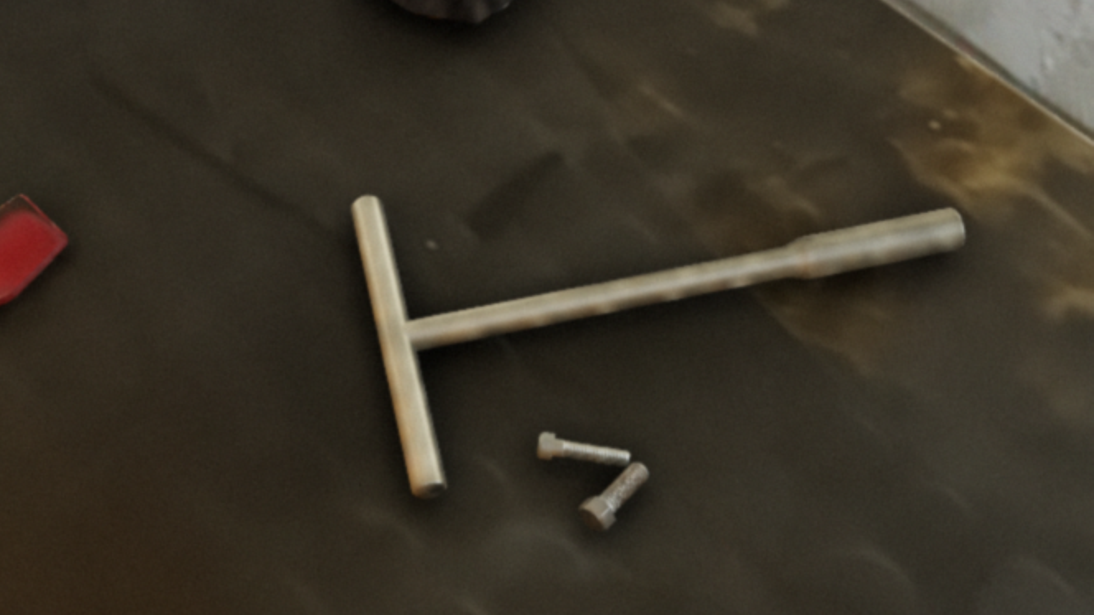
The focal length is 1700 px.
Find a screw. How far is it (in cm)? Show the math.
Location: (572, 450)
Edges: (538, 444), (627, 464)
Size in pixels = √((627 - 538)² + (464 - 444)²) = 91 px
True size ≈ 2.5 cm
Distance from the camera = focal length × true size / size in pixels = 1700 × 2.5 / 91 = 46.7 cm
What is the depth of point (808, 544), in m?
0.447
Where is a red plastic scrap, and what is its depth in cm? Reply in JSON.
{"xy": [23, 244], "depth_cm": 50.6}
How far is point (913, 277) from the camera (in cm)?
49.5
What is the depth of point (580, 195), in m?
0.516
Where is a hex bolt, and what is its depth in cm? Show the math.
Location: (597, 511)
Edges: (586, 524), (643, 466)
Size in pixels = √((643 - 586)² + (524 - 466)²) = 81 px
True size ≈ 2.2 cm
Distance from the camera = focal length × true size / size in pixels = 1700 × 2.2 / 81 = 46.2 cm
